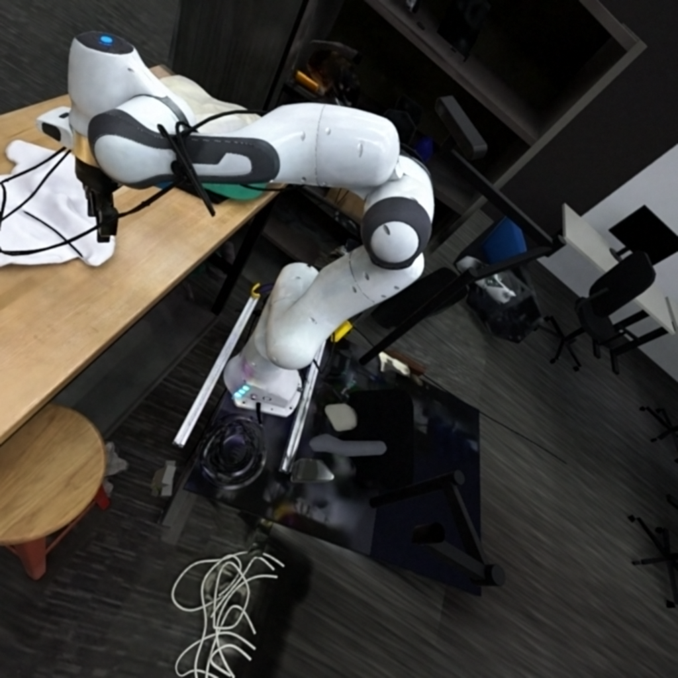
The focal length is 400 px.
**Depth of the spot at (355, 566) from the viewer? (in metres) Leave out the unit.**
1.94

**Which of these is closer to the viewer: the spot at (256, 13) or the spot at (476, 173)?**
spot at (476, 173)

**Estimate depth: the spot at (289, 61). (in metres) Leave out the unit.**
1.55

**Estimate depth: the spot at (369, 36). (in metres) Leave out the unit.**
1.76

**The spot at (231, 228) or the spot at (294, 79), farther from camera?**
spot at (294, 79)

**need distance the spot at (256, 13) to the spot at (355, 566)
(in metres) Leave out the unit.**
2.38

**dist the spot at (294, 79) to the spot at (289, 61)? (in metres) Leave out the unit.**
0.13

